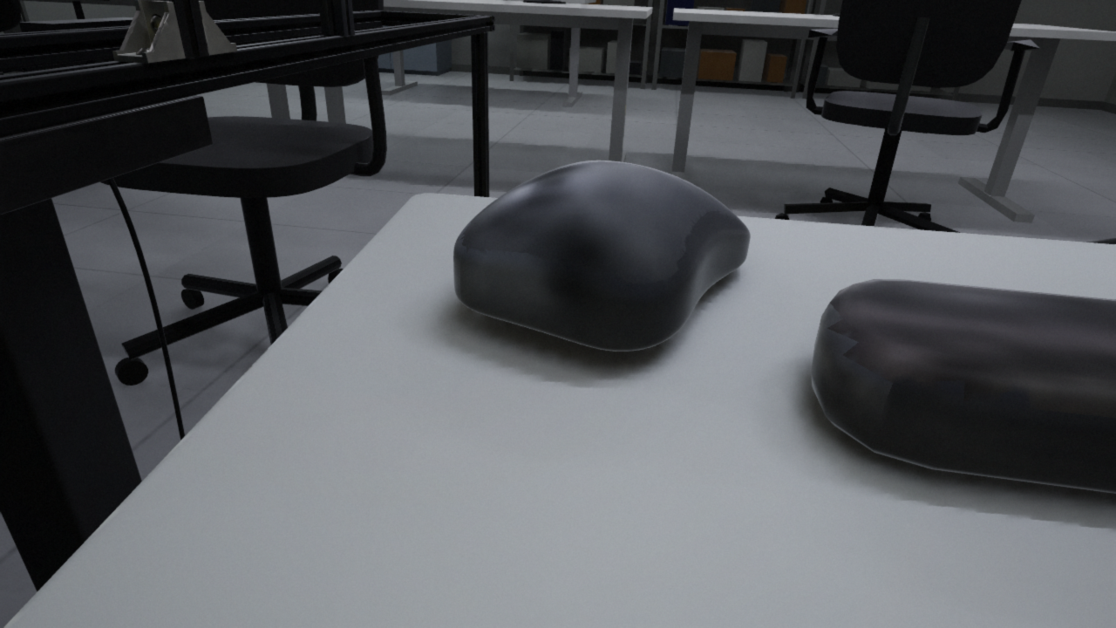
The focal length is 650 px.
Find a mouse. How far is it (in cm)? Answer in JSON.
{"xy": [560, 269], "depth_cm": 14.8}
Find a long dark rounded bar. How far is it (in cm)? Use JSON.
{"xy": [985, 379], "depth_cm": 11.6}
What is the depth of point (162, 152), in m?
0.34
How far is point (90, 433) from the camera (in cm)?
37.0
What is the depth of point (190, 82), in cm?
36.3
